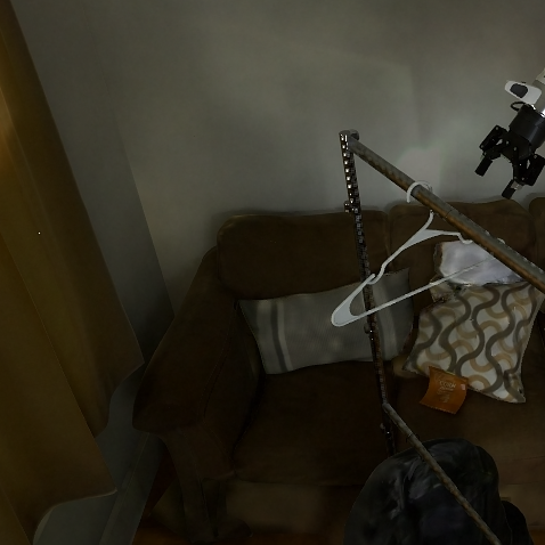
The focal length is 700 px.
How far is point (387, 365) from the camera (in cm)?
258.9
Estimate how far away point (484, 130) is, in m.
2.733
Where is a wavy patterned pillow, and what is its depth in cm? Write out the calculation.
Position in the image: (450, 330)
Opposite edges: (419, 311), (526, 344)
Size in pixels = √((526 - 419)² + (344 - 311)²) = 112 px
Physical size ≈ 39.7 cm
Depth = focal length × physical size / size in pixels = 700 × 39.7 / 112 = 248.1 cm
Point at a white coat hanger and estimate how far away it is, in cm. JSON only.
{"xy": [342, 317], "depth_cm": 129.4}
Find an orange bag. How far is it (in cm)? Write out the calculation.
Position in the image: (450, 396)
Opposite edges: (439, 409), (449, 371)
Size in pixels = √((449 - 439)² + (409 - 371)²) = 39 px
Physical size ≈ 13.2 cm
Depth = focal length × physical size / size in pixels = 700 × 13.2 / 39 = 236.9 cm
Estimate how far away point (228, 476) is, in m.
2.359
